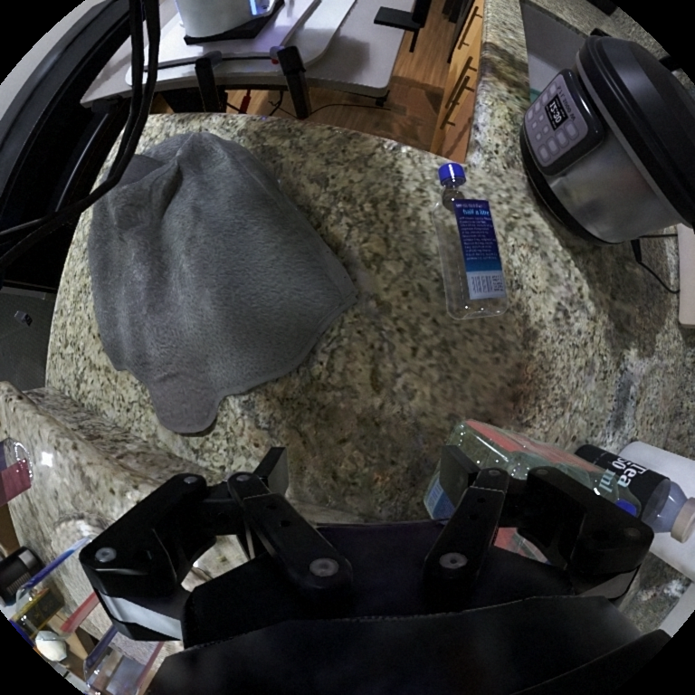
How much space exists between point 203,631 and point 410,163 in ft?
1.381

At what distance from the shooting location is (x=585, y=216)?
27.7cm

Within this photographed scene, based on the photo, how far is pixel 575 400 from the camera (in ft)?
1.120

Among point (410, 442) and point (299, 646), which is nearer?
point (299, 646)

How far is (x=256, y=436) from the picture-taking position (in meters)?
0.330

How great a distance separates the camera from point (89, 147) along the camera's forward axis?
0.644 metres

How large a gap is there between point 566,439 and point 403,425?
0.260m

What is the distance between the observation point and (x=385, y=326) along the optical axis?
0.330 m

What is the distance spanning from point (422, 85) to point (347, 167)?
151.4 cm

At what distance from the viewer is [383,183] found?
1.067 ft

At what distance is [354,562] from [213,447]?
1.078 feet

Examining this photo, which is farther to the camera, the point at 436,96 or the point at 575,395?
the point at 436,96

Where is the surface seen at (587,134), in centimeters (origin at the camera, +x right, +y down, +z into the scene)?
(24.9, -22.1, 18.2)

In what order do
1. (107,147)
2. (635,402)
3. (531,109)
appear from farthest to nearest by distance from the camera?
(107,147)
(635,402)
(531,109)

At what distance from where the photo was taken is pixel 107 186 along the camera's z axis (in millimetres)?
92

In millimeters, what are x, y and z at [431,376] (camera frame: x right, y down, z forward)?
(96, 33, 333)

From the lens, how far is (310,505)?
33.0 centimetres
